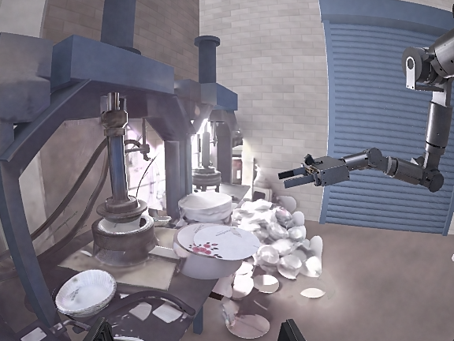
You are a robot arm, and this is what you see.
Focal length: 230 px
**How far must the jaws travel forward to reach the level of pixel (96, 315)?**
28.4 cm.

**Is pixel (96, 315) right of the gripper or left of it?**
Left.

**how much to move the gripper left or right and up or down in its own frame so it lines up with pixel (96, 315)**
22.9 cm left; 25.0 cm down.

